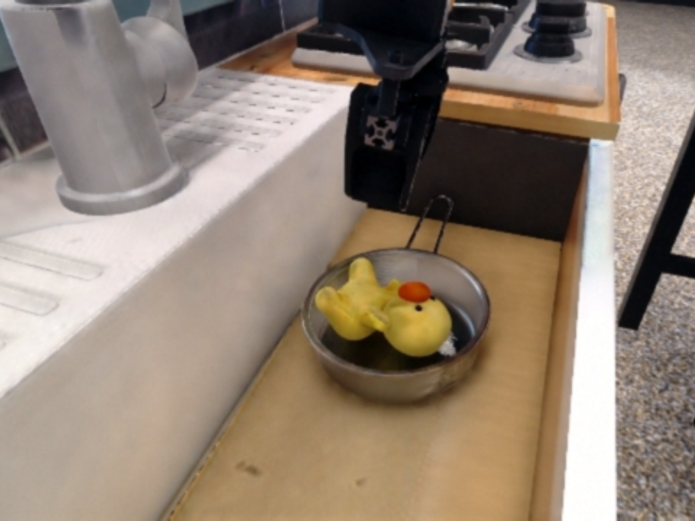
the stove knob located at 549,45 width (centimeters): 3.1
the yellow stuffed duck located at 411,308 distance from the stove knob located at 549,45 (centimeters): 22.1
the tap lever located at 184,75 distance from lens (centimeters): 22.1
